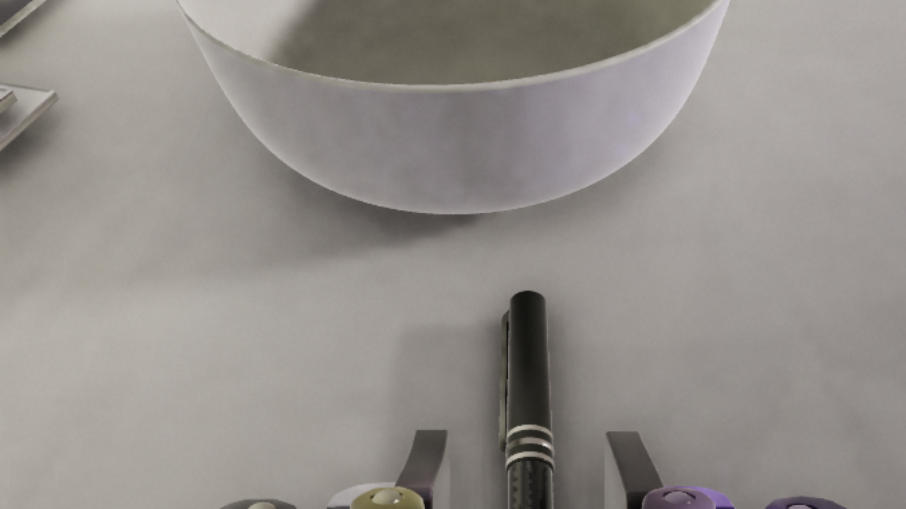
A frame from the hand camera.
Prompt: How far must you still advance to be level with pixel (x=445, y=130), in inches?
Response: Close to 1.2 inches.

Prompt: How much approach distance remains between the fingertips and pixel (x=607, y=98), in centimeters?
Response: Estimated 3.6 centimeters.

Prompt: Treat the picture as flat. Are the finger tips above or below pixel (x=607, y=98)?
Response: In the picture, the finger tips are below pixel (x=607, y=98).

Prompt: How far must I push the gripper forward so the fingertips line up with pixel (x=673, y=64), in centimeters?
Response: About 4.6 centimeters along the axis.

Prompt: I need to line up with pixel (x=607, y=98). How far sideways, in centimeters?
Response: Approximately 2.0 centimeters right.

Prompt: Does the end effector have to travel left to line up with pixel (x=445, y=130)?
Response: yes

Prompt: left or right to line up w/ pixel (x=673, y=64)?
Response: Pixel (x=673, y=64)? right.

